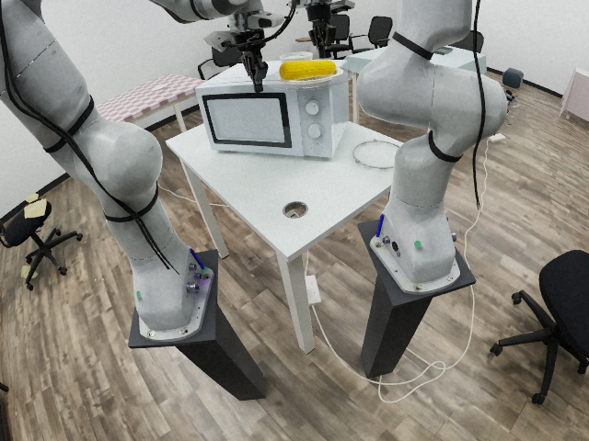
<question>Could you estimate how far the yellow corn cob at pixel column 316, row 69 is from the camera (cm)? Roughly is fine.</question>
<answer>70</answer>
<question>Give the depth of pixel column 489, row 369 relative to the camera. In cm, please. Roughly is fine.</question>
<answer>99</answer>
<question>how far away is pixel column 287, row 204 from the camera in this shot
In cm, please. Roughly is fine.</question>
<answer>77</answer>
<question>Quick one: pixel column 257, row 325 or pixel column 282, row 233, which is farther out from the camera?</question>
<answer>pixel column 257, row 325</answer>
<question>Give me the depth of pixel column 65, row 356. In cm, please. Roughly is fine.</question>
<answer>121</answer>
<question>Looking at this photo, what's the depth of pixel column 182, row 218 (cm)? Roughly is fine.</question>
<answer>199</answer>
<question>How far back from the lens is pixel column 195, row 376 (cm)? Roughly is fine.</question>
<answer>116</answer>
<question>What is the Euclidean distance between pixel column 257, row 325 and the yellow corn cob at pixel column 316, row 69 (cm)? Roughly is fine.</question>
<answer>112</answer>
